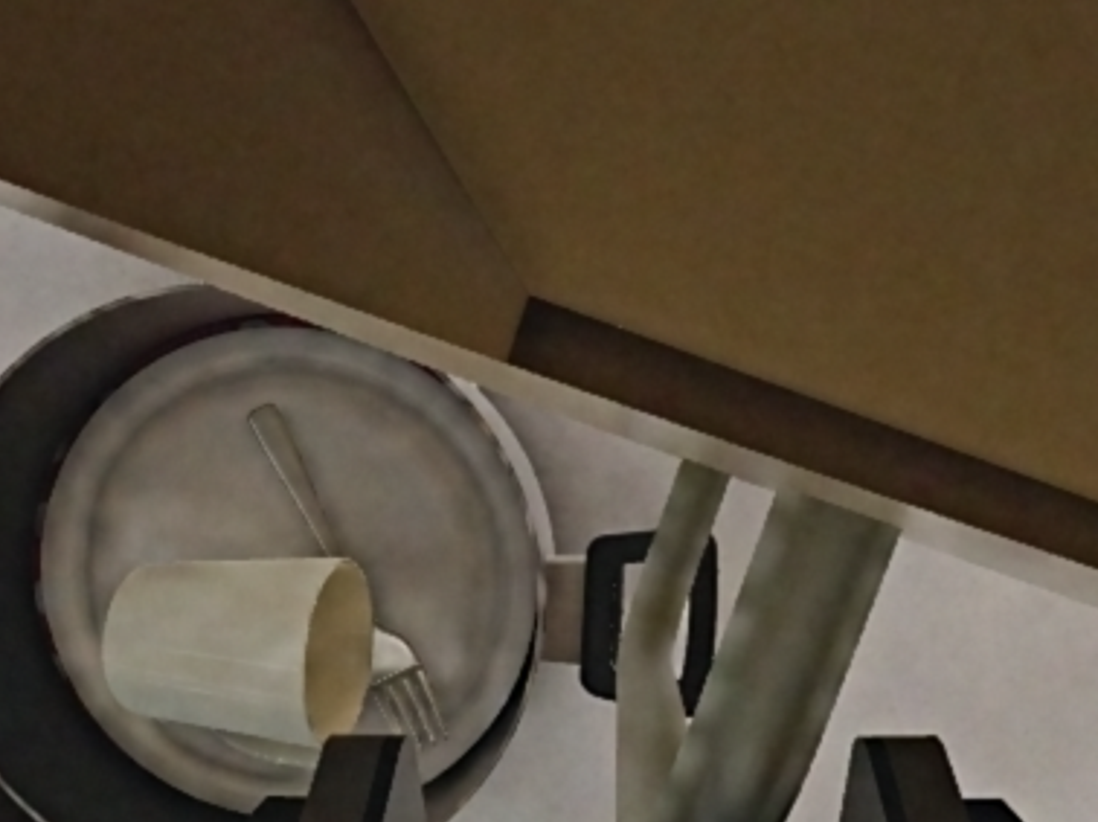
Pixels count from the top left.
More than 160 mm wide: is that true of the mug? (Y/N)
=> N
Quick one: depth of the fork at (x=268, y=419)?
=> roughly 499 mm
